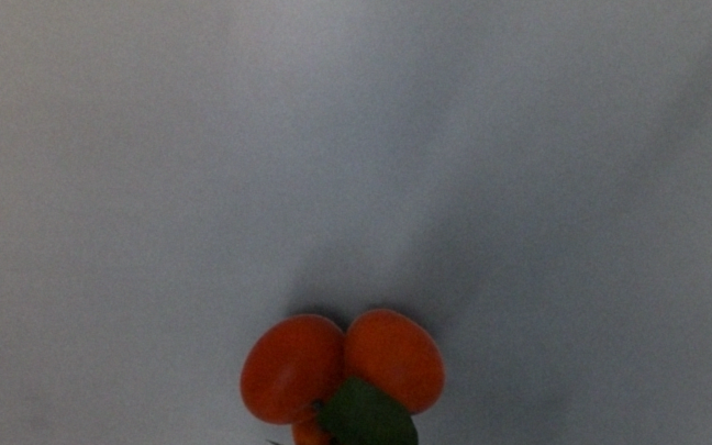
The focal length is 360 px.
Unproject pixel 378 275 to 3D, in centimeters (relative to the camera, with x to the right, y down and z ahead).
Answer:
(1.2, 2.4, 15.5)

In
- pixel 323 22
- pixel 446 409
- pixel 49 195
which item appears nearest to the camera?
pixel 323 22

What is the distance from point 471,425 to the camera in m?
0.179

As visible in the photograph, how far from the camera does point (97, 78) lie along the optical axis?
14.0 cm

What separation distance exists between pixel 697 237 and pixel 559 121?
0.083 m

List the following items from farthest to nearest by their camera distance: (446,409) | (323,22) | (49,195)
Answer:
(446,409) → (49,195) → (323,22)

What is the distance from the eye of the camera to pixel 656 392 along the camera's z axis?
163mm

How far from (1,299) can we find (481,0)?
228mm

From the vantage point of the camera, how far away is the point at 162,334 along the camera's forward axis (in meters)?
0.175

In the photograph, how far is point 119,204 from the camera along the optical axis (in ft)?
0.508

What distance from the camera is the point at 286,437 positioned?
19.2cm

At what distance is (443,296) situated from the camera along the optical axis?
0.155 metres

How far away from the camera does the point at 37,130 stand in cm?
14.8

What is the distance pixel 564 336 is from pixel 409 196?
0.103 meters

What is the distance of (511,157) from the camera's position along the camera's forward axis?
13.4cm

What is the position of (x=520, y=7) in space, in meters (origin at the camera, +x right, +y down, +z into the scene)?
(0.056, -0.070, 0.119)

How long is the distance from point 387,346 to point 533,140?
95 mm

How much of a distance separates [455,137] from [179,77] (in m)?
0.099

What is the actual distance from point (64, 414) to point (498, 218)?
23.7 cm

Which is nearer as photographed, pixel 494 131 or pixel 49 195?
pixel 494 131

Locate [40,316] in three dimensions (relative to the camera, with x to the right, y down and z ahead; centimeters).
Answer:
(-13.8, 4.4, 17.6)

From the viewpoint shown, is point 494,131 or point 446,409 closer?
point 494,131

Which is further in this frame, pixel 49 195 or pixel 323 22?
pixel 49 195
